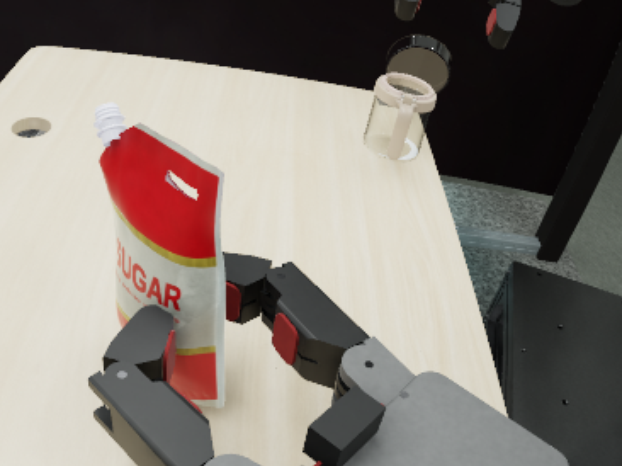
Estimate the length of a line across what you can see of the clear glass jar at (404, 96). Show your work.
Real size ~ 7.7 cm
Endpoints: (375, 84), (433, 109)
Size in pixels = sqrt((433 - 375)**2 + (109 - 84)**2) = 63 px
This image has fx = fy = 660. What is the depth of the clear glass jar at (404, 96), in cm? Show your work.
Depth = focal length * real size / size in pixels = 660 * 7.7 / 63 = 80.7 cm
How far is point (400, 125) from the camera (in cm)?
75.5
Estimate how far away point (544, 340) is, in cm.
109.9
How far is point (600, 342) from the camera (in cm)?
112.1
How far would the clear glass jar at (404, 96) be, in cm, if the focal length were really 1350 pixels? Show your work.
Depth = focal length * real size / size in pixels = 1350 * 7.7 / 63 = 165.0 cm
